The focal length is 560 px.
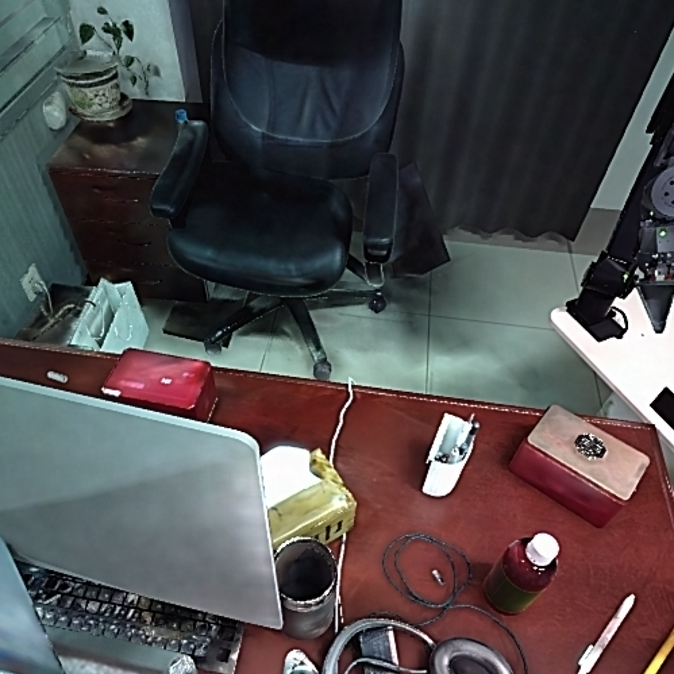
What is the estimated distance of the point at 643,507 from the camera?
33.81 inches

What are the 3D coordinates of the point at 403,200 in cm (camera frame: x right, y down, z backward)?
(23.5, -49.0, -212.3)

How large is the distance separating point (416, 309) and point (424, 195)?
415 millimetres

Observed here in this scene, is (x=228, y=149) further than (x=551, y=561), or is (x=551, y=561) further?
(x=228, y=149)

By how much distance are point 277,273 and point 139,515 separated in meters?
1.222

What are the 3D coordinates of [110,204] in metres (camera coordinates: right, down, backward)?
(-0.710, -0.408, -1.746)

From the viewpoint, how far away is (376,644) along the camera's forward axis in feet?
2.206

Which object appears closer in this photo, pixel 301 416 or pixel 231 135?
pixel 301 416

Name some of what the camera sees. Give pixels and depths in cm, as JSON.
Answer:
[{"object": "leather chair", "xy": [253, 214], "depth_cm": 168.1}, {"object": "dark red bottle", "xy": [508, 578], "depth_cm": 66.9}]

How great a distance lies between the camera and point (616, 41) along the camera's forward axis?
186.1cm

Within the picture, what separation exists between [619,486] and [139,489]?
67.3 cm

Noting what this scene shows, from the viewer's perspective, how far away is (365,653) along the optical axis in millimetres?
665

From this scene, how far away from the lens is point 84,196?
173.0 cm

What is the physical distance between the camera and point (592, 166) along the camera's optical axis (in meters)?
2.173

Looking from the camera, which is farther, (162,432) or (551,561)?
(551,561)

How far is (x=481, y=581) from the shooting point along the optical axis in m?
0.764

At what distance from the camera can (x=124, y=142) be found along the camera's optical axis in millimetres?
1774

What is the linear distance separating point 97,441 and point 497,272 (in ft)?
7.037
